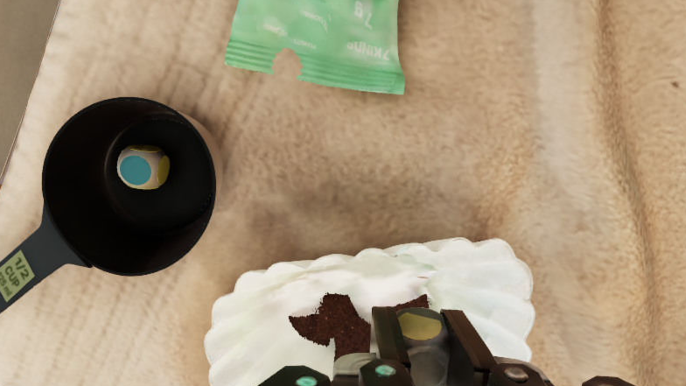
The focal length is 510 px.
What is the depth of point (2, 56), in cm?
104.9
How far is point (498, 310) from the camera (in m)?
0.256
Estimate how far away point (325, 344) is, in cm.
29.4
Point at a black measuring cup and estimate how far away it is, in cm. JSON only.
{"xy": [188, 195], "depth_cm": 27.4}
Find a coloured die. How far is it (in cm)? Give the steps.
Position in the image: (134, 166)
Endpoints: (117, 166), (169, 166)
Span in the image = 169 - 117 = 52 px
True span ≈ 2.6 cm
Depth = focal length · true span / span in the image = 510 · 2.6 / 52 = 25.5 cm
